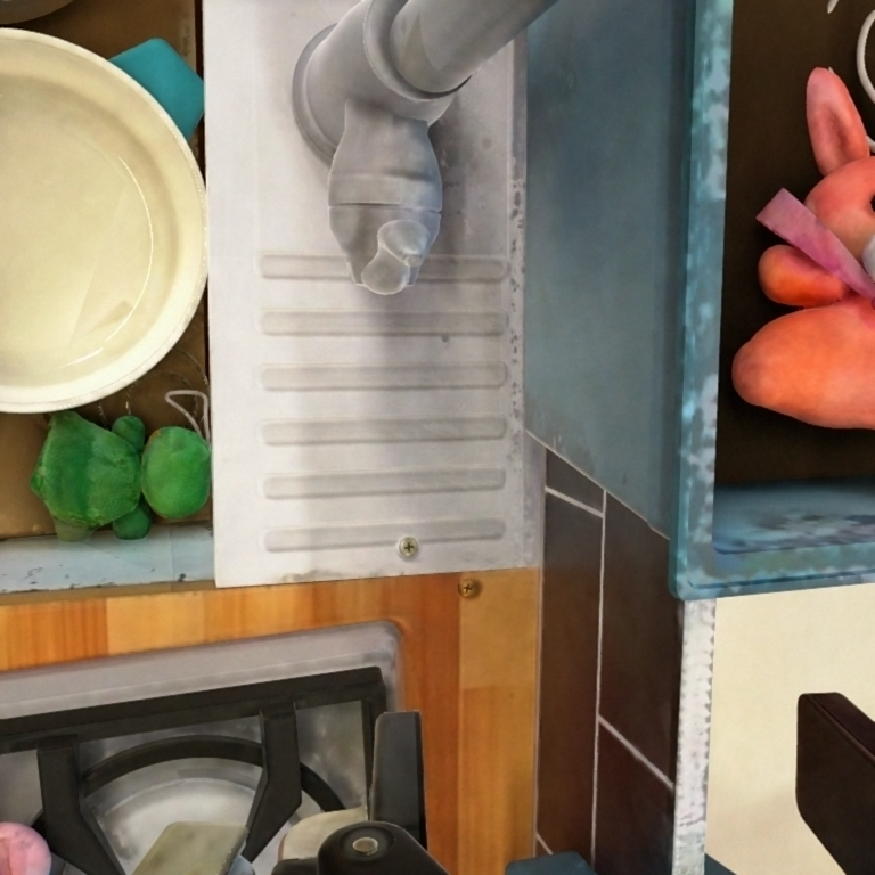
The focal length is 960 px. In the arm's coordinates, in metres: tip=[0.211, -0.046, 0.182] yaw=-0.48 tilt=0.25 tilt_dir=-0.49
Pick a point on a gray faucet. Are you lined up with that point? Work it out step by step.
Gray faucet: at (394, 166)
Spot straight below the gripper: (375, 518)
Error right in the image ≈ -0.004 m
Error up in the image ≈ 0.111 m
Image right, in the arm's axes = (cos(yaw), sin(yaw)) = (cos(-0.48), sin(-0.48)) = (0.887, -0.462)
Image up, in the arm's axes = (-sin(yaw), cos(yaw)) = (0.462, 0.887)
Move = error right × image right + error up × image up = -0.004 × (0.887, -0.462) + 0.111 × (0.462, 0.887) = (0.048, 0.100) m
New position = tip + move = (0.211, -0.046) + (0.048, 0.100) = (0.259, 0.054) m
Length of the move = √(0.048² + 0.100²) = 0.111 m
Lined up (within 0.02 m)? 0.111 ≥ 0.02, so no
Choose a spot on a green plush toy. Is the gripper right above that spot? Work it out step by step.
Green plush toy: at (79, 477)
Spot straight below the gripper: (375, 518)
Error right in the image ≈ -0.100 m
Error up in the image ≈ 0.012 m
Image right, in the arm's axes = (cos(yaw), sin(yaw)) = (cos(-0.48), sin(-0.48)) = (0.887, -0.462)
Image up, in the arm's axes = (-sin(yaw), cos(yaw)) = (0.462, 0.887)
Move = error right × image right + error up × image up = -0.100 × (0.887, -0.462) + 0.012 × (0.462, 0.887) = (-0.083, 0.057) m
New position = tip + move = (0.211, -0.046) + (-0.083, 0.057) = (0.128, 0.011) m
Length of the move = √((-0.083)² + 0.057²) = 0.101 m
Lined up (within 0.02 m)? 0.101 ≥ 0.02, so no
